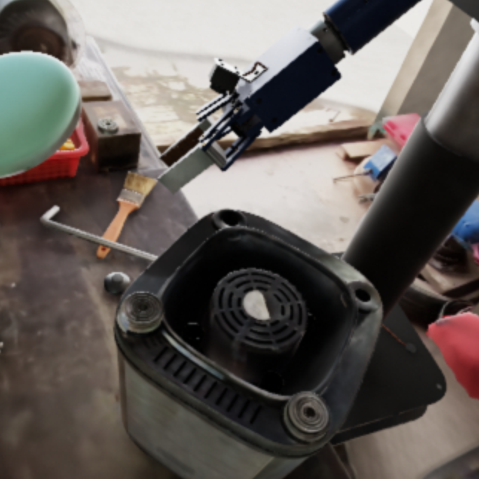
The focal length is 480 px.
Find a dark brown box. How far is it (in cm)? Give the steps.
Pixel: (103, 145)
Edges: (107, 101), (117, 170)
Size in the image = sqrt((117 - 107)^2 + (170 - 101)^2) = 70 px
Actual size ≈ 12.6 cm
Distance from the camera = focal length * actual size / size in the image = 480 * 12.6 / 70 = 86.4 cm
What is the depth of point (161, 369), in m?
0.368
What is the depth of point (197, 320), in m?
0.471
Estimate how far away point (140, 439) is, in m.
0.481
